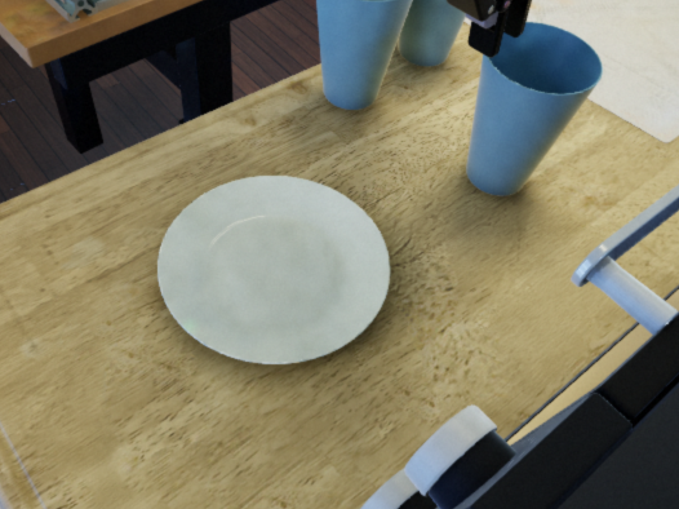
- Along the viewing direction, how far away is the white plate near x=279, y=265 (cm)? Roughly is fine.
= 50
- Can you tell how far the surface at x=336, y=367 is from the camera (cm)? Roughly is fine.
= 46
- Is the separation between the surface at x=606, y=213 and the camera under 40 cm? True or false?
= false
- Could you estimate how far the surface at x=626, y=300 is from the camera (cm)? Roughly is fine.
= 27
